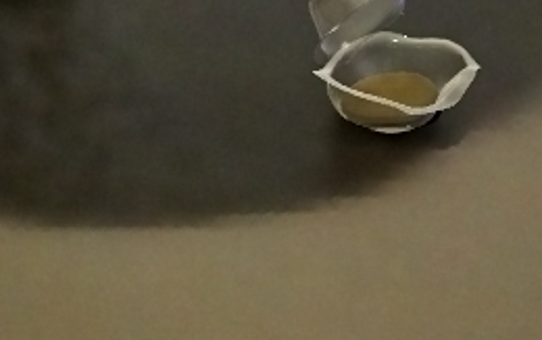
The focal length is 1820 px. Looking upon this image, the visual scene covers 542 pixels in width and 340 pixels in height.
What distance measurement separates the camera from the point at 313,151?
431mm

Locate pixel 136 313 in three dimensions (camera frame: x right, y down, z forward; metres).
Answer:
(-0.026, 0.028, 0.347)

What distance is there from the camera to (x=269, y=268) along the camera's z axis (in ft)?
1.21

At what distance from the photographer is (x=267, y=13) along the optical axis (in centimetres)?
54.1

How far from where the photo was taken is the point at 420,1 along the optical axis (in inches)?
21.83

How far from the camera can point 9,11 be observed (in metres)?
0.54

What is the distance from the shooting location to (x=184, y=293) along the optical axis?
35.6 centimetres

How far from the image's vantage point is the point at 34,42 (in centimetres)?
51.3

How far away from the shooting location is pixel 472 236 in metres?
0.38

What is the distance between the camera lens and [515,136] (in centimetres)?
44.1
